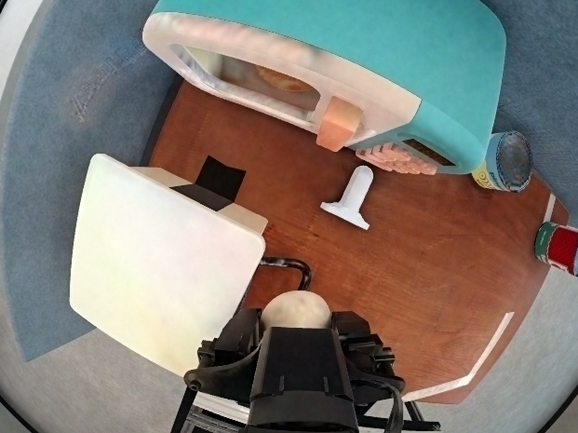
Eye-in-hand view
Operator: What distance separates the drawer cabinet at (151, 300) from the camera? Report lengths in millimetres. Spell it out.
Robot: one hundred sixty-seven millimetres
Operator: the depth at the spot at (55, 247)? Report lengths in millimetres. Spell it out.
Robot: one hundred eighty-five millimetres
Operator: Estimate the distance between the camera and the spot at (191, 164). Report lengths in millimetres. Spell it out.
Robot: two hundred forty-nine millimetres
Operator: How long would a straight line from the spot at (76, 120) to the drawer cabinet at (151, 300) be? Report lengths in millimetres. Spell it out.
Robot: one hundred seventy-two millimetres
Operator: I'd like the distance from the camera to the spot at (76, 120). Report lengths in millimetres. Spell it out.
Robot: one hundred sixty-six millimetres
